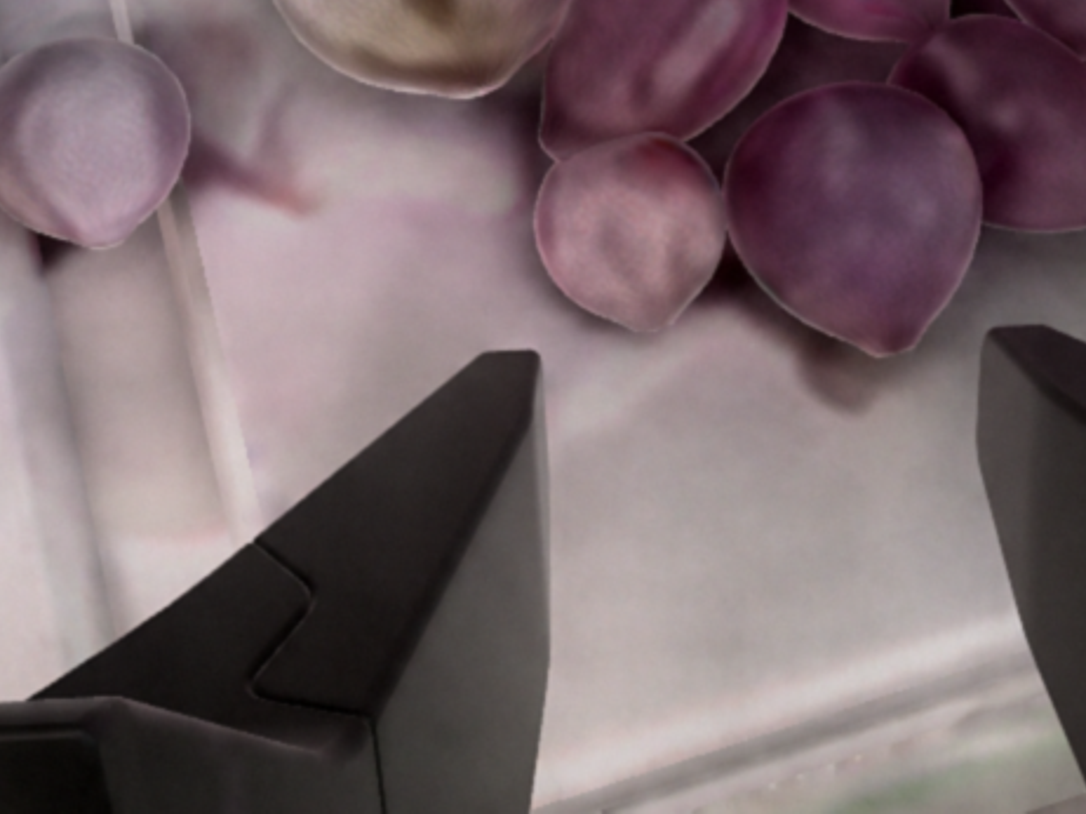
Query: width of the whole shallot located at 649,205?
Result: 0.8in.
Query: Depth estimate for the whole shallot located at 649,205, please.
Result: 6.2in.
